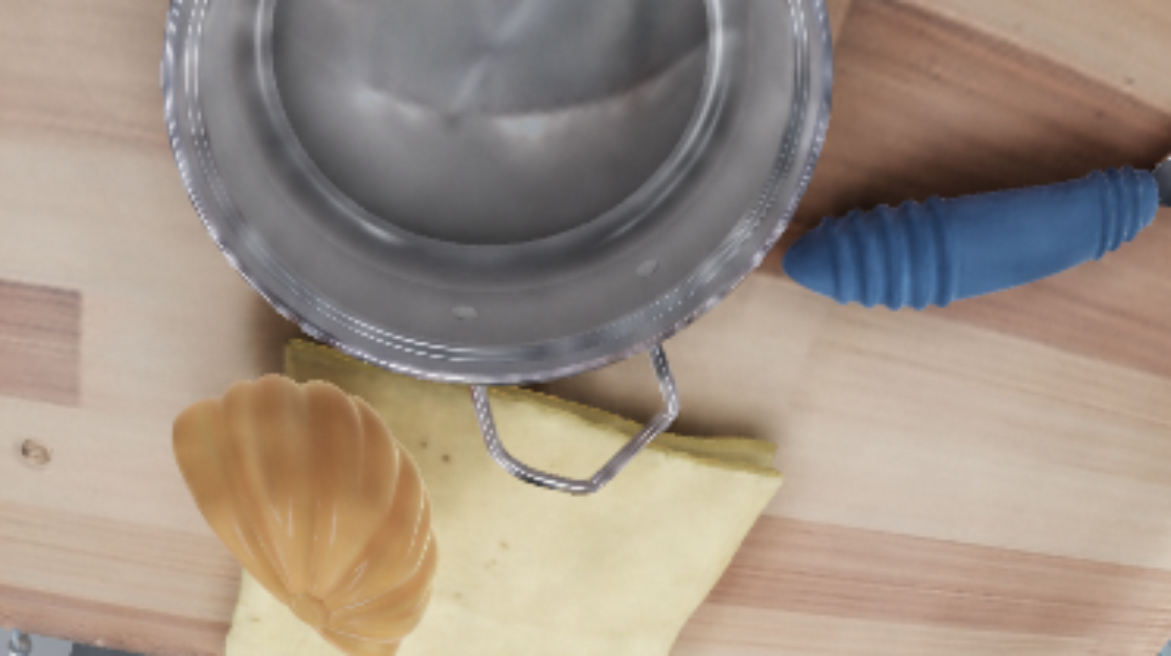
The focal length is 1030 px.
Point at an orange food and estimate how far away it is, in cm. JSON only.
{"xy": [334, 513], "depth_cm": 16.4}
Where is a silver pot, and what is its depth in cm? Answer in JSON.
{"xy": [488, 64], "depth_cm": 16.6}
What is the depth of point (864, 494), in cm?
22.8
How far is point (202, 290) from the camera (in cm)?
19.3
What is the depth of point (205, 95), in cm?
14.5
